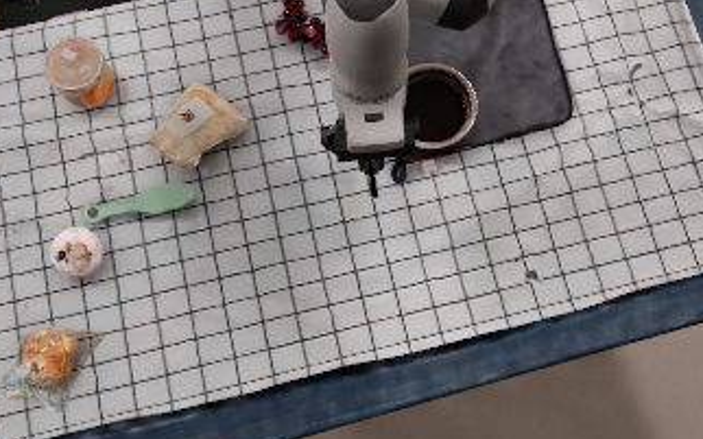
Estimate the distance that separates the green brush at 162,199 and the pink cake at 68,245. (Unit: meters)
It comes to 0.14 m.
How far do you reckon the clear plastic tub at 90,99 is from the surface at 522,42? (Unit: meters)
Close to 0.65 m.
how far between the surface at 367,383 and the bread bun at 68,350
(Unit: meters)
0.40 m or so.
So how far away from us is the green brush at 162,199 in this picture? (Unit: meters)
Its depth is about 1.22 m.
From the camera, how far is the surface at 367,383? (Unit: meters)
Looks like 1.15 m.
The surface at 509,116 from the surface at 599,333, distance? (Unit: meters)
0.34 m or so.
